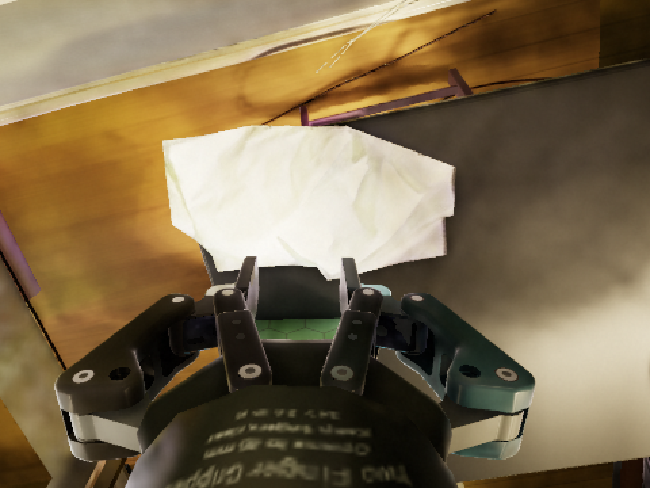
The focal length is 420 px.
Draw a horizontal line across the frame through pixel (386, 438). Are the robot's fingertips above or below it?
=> above
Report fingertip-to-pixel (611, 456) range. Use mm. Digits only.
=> 397
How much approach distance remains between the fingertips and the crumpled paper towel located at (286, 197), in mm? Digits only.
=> 89
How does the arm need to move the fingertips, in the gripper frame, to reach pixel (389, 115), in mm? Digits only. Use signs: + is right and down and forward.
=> [60, -70, 103]
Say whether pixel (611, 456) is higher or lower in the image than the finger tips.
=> lower
